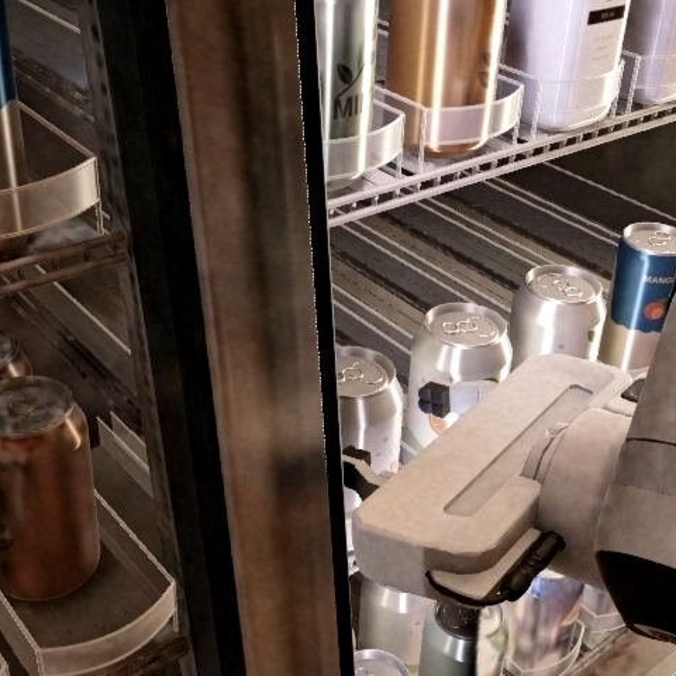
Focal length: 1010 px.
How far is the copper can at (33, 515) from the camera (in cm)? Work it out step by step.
Physical span ≈ 12.8 cm
Opposite edges: (18, 376), (42, 599)
Span in pixels = √((42 - 18)² + (599 - 376)²) = 224 px
Distance = focal length · physical span / span in pixels = 1010 · 12.8 / 224 = 57.7 cm
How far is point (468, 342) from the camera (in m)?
0.643
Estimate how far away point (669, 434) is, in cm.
38.4
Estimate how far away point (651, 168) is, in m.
1.026
